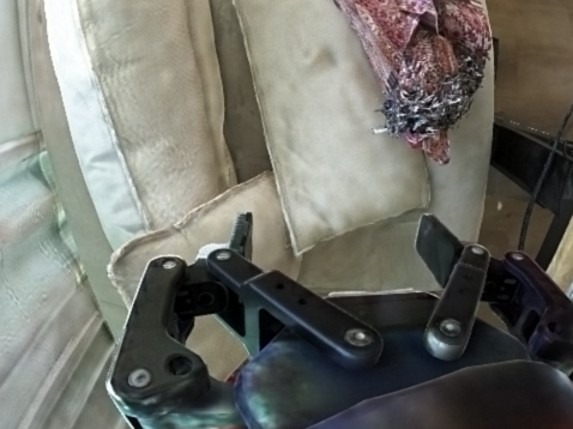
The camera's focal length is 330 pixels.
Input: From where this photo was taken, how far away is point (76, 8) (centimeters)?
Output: 31.4
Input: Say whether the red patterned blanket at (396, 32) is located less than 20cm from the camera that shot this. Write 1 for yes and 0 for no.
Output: 0
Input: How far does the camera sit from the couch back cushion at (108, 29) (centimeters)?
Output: 35.6
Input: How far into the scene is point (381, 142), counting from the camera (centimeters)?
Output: 62.1
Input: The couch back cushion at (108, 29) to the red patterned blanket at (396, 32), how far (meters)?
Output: 0.425
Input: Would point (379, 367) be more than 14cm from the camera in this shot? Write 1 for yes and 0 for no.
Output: 0
